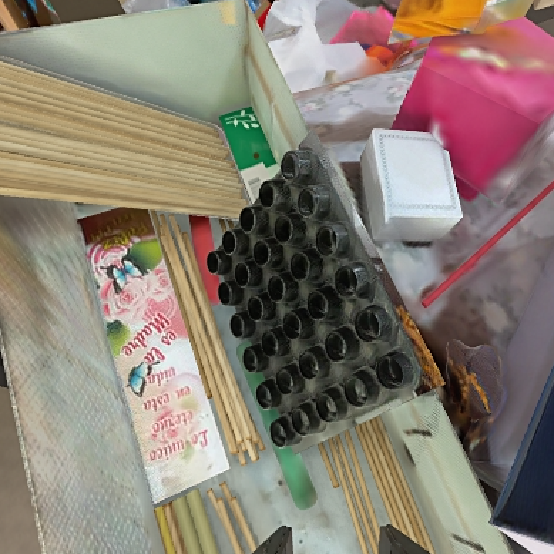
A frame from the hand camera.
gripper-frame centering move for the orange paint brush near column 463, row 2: right by 6.4 centimeters and up by 14.4 centimeters
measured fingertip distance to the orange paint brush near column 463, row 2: 22.7 centimeters
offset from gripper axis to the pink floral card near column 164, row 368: left by 9.8 centimeters and down by 4.7 centimeters
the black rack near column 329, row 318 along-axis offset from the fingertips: 10.4 centimeters
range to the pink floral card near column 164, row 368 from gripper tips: 17.6 centimeters
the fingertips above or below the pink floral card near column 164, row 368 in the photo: below
